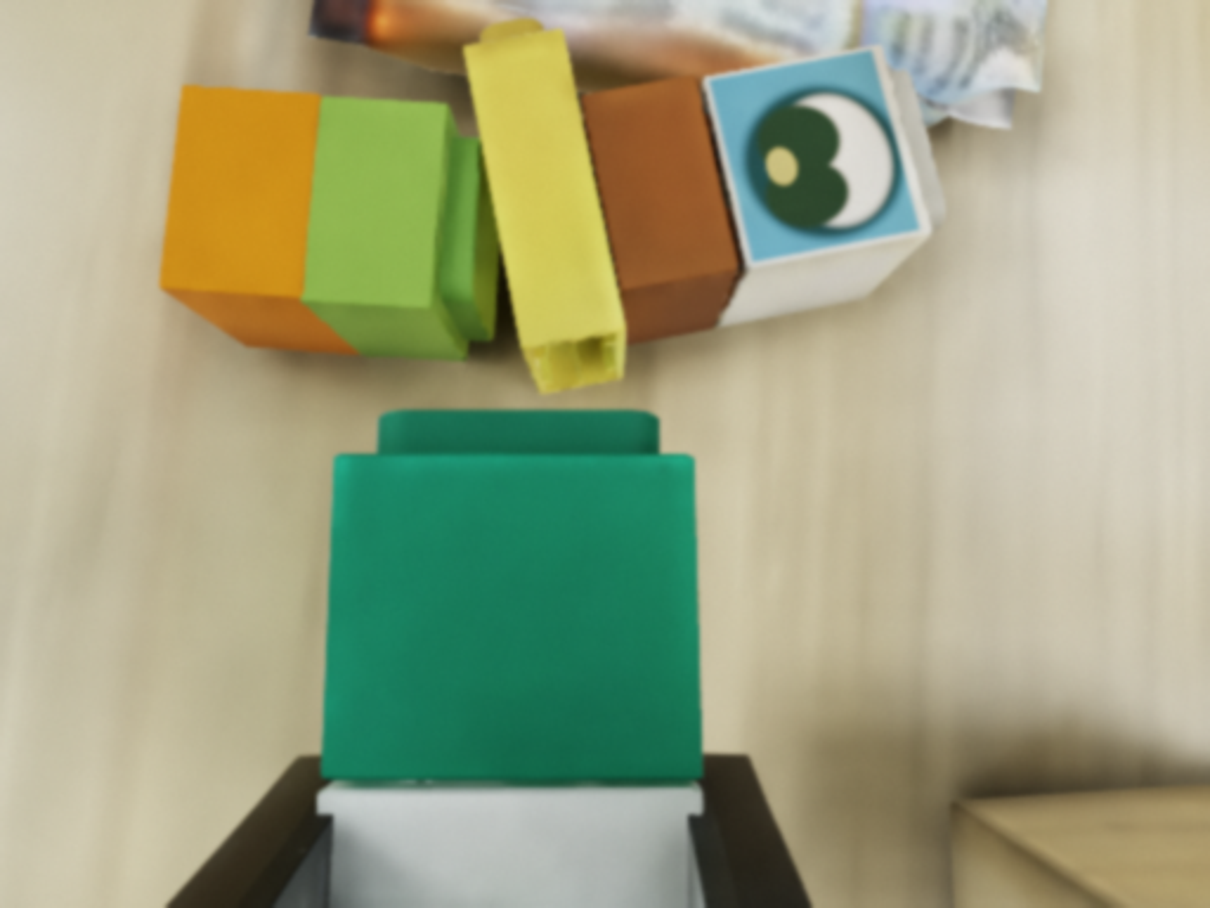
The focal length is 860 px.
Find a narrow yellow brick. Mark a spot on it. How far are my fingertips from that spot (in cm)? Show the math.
Where the fingertips would meet: pixel (527, 852), depth ≈ 8.6 cm
Narrow yellow brick: pixel (549, 232), depth ≈ 12.9 cm
Forward = object depth − fingertip depth = 12.9 − 8.6 = 4.3 cm
Right of the fingertips ≈ -0.1 cm
Down from the fingertips ≈ -7.3 cm
Distance = √(forward² + right² + down²) = √(4.3² + (-0.1)² + (-7.3)²) = 8.5 cm
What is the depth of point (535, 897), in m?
0.07
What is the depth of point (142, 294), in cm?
16.1
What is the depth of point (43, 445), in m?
0.16
